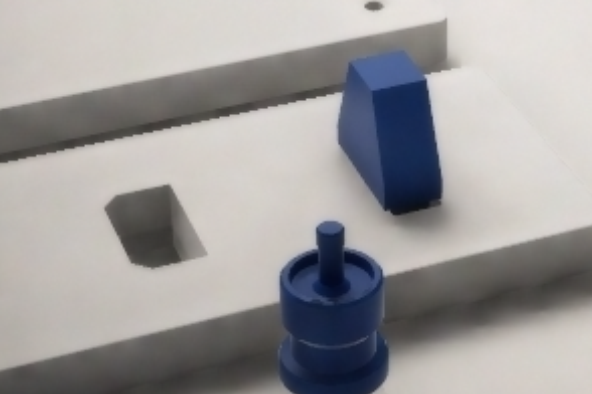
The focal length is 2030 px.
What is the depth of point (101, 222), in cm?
29.4
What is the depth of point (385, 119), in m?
0.294
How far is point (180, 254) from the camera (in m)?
0.306
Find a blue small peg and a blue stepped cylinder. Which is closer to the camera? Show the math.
Blue small peg: pixel (395, 127), depth ≈ 29.5 cm
Blue stepped cylinder: pixel (343, 350), depth ≈ 25.2 cm
Compare the depths: 25.2 < 29.5
Closer: blue stepped cylinder
